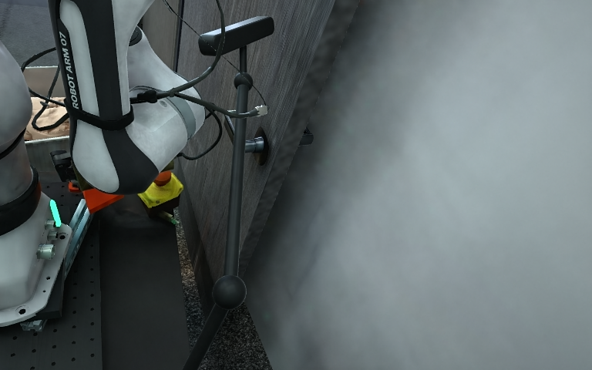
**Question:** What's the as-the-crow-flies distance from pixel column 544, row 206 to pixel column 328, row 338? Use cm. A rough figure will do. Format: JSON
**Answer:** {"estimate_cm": 72}

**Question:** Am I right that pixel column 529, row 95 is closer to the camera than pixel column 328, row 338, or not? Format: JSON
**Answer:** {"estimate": true}

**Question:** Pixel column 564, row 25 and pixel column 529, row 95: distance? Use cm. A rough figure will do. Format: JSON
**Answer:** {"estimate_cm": 9}

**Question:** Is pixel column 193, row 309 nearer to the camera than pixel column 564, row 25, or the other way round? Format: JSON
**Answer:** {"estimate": "pixel column 564, row 25"}

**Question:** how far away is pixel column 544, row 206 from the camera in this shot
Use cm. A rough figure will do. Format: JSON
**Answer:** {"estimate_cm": 51}

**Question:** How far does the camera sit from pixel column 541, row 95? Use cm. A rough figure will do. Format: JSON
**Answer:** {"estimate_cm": 50}

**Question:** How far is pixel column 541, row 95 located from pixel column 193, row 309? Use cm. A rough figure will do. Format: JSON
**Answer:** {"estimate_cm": 140}

